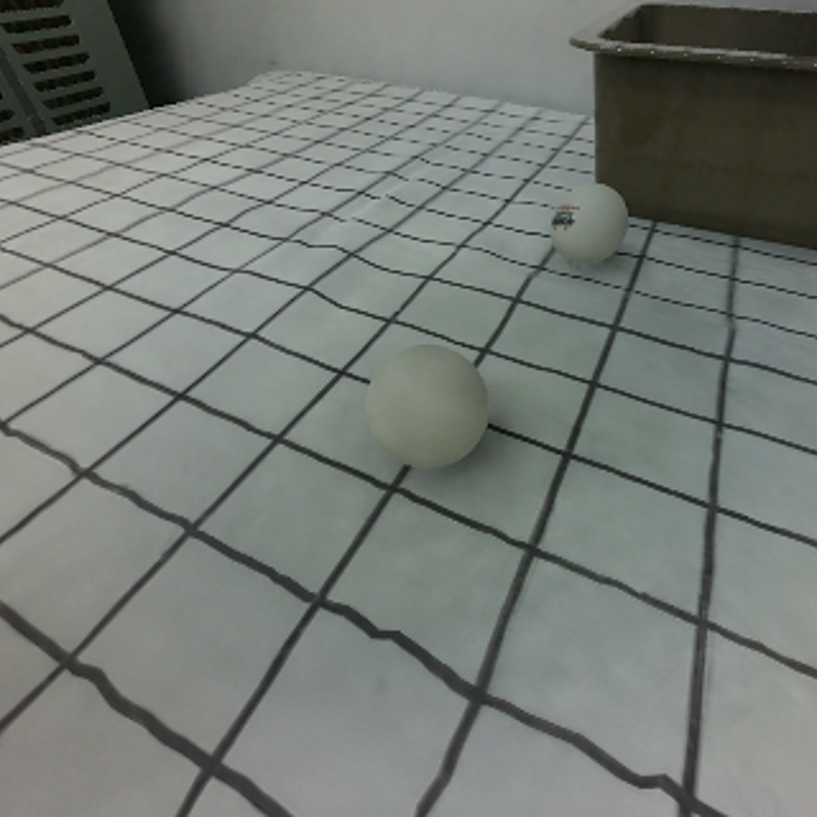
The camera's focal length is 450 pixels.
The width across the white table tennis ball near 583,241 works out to 39 millimetres.
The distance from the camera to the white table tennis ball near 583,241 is 229 millimetres.
